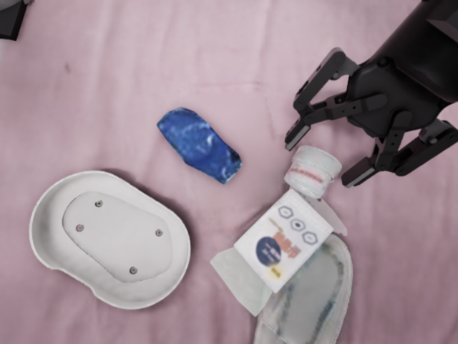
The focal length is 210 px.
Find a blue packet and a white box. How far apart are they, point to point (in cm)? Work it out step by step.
Blue packet: pixel (200, 136), depth ≈ 24.6 cm
White box: pixel (260, 267), depth ≈ 23.8 cm
Difference in the image plane ≈ 16.9 cm
Depth difference = 24.6 - 23.8 = 0.8 cm
Straight-line distance = sqrt(difference in the image plane^2 + depth difference^2) = sqrt(16.9^2 + 0.8^2) = 16.9 cm
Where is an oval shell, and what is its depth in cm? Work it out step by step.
Pixel: (70, 250)
Opposite edges: (41, 196), (180, 281)
Apparent size = sqrt((180 - 41)^2 + (281 - 196)^2) = 163 px
Actual size ≈ 17.1 cm
Distance from the camera = focal length * actual size / apparent size = 210 * 17.1 / 163 = 22.0 cm
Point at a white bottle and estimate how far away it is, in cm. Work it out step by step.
Pixel: (298, 177)
Opposite edges: (290, 167), (325, 188)
Apparent size = sqrt((325 - 290)^2 + (188 - 167)^2) = 41 px
Actual size ≈ 4.6 cm
Distance from the camera = focal length * actual size / apparent size = 210 * 4.6 / 41 = 23.6 cm
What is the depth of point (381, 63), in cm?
16.8
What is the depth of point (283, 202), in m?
0.259
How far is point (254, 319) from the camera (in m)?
0.246
